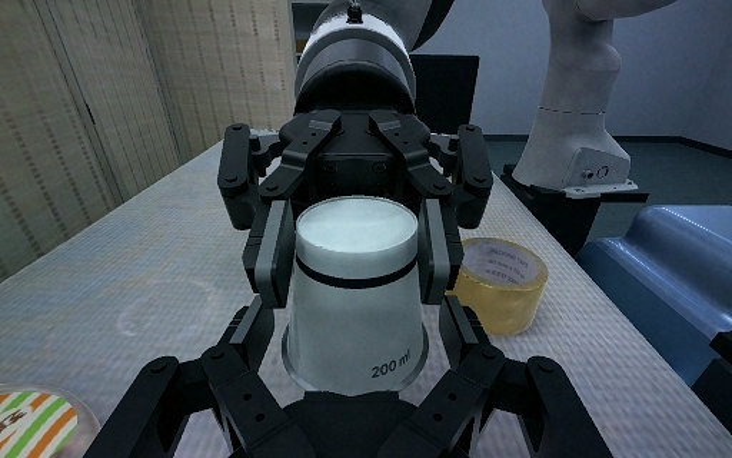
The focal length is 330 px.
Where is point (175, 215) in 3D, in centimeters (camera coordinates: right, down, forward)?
(-31.2, -2.2, 53.3)

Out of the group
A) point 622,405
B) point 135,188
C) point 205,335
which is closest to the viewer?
point 622,405

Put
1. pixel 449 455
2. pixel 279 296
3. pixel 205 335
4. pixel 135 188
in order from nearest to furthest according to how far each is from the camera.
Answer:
pixel 449 455, pixel 279 296, pixel 205 335, pixel 135 188

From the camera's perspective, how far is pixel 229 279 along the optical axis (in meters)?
0.39

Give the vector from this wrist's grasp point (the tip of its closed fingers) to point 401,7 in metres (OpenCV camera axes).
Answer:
(0.031, -0.208, 0.076)

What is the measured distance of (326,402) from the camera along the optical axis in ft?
0.34

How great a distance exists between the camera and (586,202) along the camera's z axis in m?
0.61

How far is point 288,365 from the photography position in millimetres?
158

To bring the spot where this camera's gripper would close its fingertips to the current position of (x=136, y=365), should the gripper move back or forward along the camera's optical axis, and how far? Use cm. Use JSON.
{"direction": "forward", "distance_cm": 11.1}

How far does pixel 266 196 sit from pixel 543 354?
0.969 ft

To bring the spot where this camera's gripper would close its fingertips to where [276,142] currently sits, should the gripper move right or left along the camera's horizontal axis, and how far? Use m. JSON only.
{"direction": "left", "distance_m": 0.044}

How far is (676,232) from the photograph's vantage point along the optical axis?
1.556 feet

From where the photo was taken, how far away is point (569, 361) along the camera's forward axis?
294mm

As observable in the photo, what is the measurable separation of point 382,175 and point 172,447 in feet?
0.44

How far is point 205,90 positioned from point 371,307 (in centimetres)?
124.2

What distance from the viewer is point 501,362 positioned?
0.12 metres

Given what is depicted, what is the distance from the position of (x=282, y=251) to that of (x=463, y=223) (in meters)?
0.08

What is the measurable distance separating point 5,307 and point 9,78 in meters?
0.41

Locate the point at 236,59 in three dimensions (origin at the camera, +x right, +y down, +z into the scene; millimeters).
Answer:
(-419, -549, 1056)

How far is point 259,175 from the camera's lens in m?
0.18

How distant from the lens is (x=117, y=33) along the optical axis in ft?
2.83

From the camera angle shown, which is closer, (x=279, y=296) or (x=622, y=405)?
(x=279, y=296)

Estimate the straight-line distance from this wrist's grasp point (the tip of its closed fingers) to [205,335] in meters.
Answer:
0.22

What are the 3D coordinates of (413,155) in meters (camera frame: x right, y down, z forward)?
(0.021, -0.033, 0.146)

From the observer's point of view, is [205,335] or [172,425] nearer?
[172,425]

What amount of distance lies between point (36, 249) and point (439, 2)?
71.8cm
